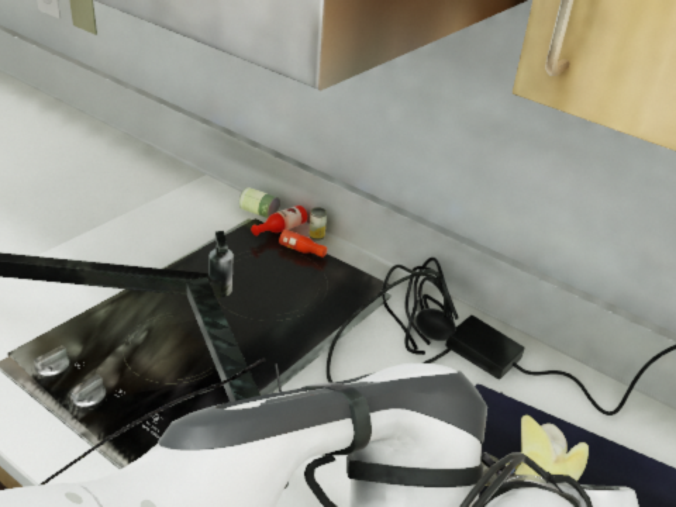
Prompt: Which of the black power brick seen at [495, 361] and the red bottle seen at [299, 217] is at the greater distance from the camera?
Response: The red bottle

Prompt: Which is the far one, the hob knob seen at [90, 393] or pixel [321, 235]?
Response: Pixel [321, 235]

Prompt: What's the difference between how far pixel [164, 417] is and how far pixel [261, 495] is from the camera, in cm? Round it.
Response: 52 cm

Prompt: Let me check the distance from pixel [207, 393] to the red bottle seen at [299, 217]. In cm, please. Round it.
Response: 41 cm

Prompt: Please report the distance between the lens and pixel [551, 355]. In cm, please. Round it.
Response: 105 cm

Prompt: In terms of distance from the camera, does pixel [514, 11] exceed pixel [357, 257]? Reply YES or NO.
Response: NO

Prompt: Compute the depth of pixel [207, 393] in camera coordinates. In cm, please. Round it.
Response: 95 cm

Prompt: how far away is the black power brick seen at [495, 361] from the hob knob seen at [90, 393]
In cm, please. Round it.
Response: 53 cm

